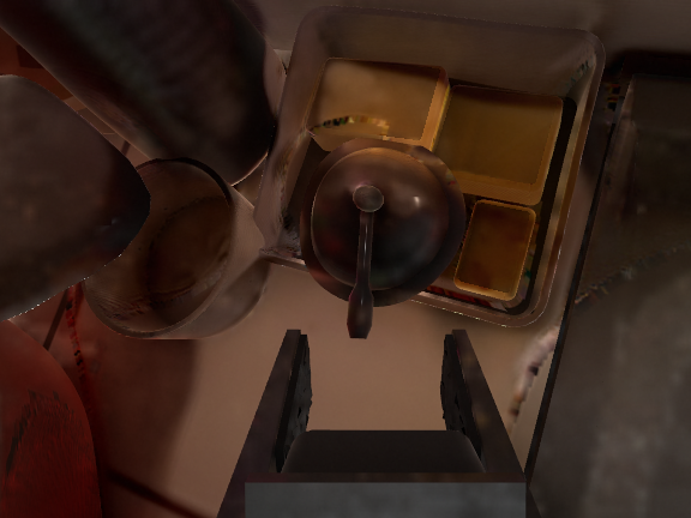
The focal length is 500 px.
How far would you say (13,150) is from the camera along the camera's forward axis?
0.11m

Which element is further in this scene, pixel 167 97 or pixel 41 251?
pixel 167 97

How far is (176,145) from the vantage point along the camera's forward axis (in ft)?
0.68

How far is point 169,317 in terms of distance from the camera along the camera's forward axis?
24.0 cm

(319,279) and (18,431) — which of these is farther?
(319,279)

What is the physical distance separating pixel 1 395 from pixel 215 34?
0.459 ft

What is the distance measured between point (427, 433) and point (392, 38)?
0.19 metres

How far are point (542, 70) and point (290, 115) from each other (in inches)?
4.16

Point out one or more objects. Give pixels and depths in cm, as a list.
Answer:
- amber rectangular block [527, 126]: 18.2 cm

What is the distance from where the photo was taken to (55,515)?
7.58 inches

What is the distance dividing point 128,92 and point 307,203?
7.6 cm

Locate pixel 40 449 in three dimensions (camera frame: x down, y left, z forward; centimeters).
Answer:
(6.7, 10.7, 18.2)

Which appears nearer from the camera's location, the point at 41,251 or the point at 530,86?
the point at 41,251

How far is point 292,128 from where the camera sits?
22.3cm

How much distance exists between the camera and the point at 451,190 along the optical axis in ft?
0.61

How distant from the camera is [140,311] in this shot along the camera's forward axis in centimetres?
23.3

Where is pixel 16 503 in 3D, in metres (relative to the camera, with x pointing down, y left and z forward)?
(0.077, 0.103, 0.162)

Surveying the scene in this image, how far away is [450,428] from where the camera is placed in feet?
0.43
